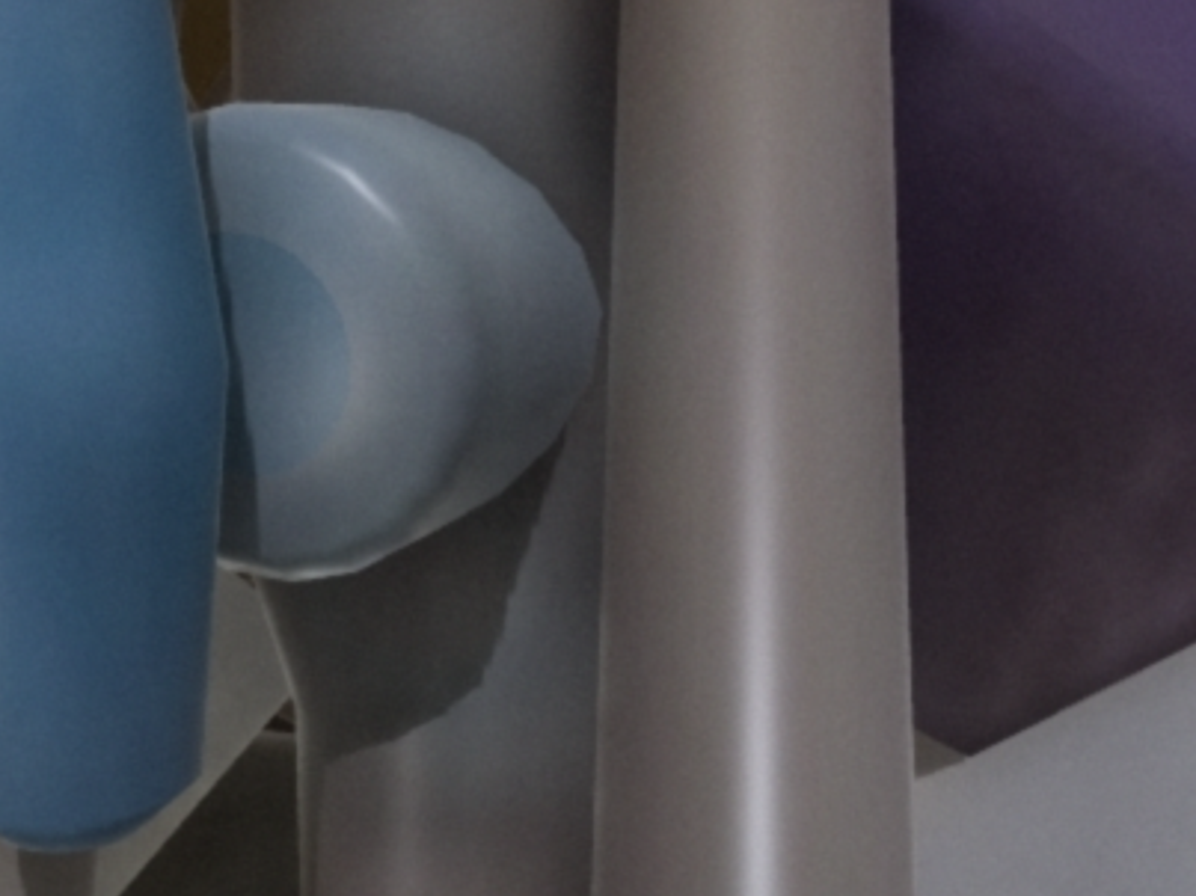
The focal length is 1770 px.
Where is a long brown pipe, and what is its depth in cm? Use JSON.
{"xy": [722, 360], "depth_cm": 11.2}
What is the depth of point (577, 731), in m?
0.150
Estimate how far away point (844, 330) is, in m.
0.115
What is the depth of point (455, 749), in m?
0.145
